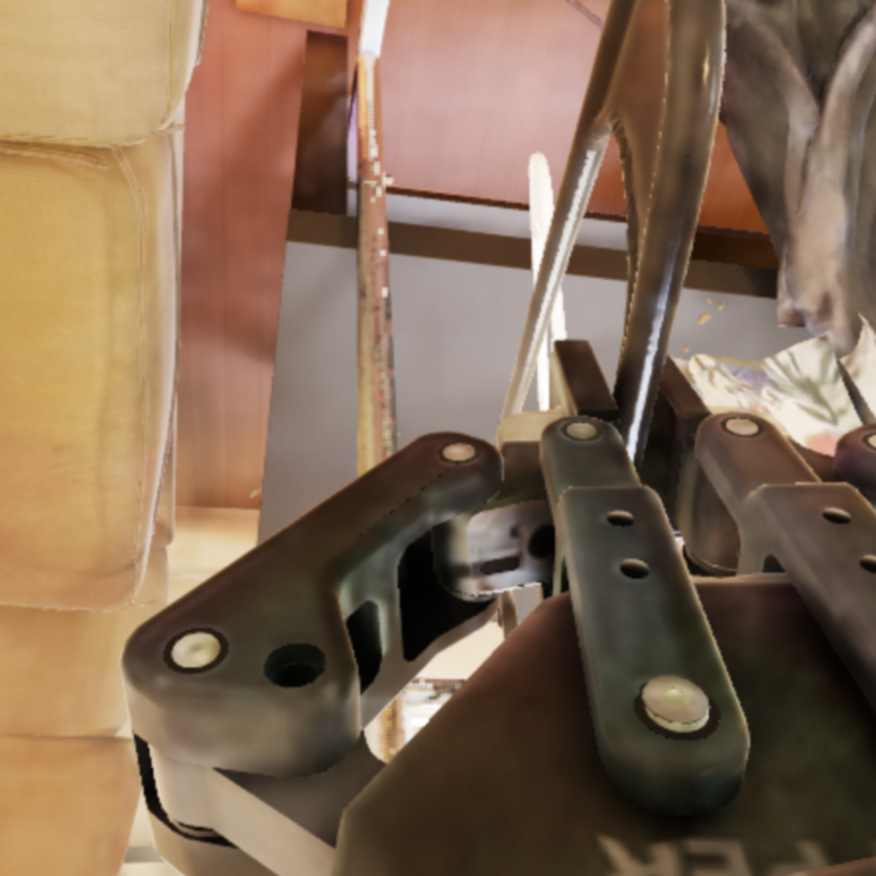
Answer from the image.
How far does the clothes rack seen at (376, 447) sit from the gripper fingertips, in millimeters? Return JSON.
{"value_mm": 365}

